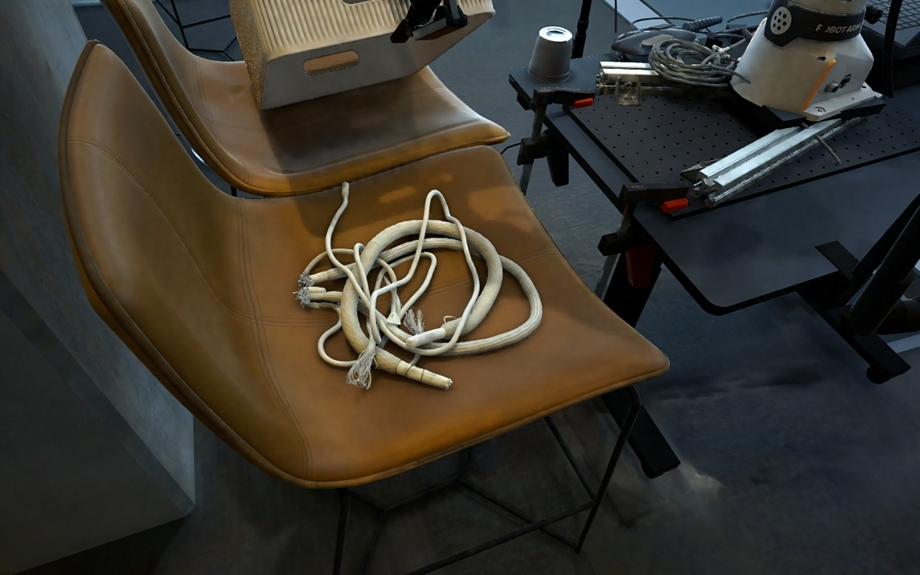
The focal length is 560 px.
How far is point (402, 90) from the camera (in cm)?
101.4
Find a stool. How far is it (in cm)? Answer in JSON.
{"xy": [216, 19], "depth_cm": 206.7}
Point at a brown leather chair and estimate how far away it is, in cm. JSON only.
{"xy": [262, 151], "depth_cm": 86.2}
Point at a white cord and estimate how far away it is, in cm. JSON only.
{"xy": [433, 264], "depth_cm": 71.9}
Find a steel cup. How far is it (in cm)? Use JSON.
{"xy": [557, 70], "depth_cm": 97.8}
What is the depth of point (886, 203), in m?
0.81
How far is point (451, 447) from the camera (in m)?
0.55
